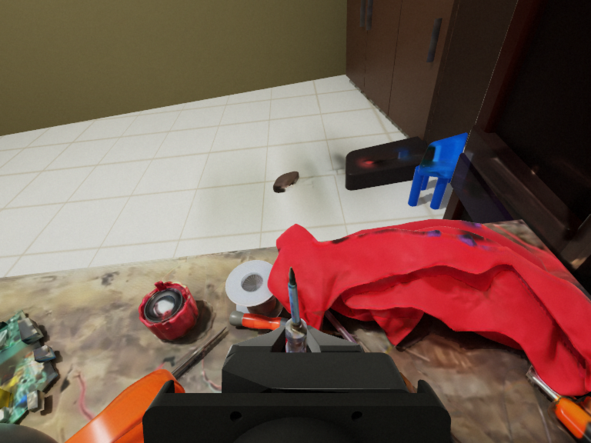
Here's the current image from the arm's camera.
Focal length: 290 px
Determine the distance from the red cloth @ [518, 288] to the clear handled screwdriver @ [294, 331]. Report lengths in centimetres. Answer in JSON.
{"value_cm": 19.6}
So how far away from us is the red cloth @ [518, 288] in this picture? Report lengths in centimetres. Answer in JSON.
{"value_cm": 24.2}
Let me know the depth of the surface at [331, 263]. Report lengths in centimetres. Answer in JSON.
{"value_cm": 27.1}
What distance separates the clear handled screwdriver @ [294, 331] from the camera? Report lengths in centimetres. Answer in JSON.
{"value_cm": 18.5}
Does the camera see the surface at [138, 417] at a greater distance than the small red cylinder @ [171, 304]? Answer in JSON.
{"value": false}
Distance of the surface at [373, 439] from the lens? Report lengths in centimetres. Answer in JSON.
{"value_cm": 9.7}
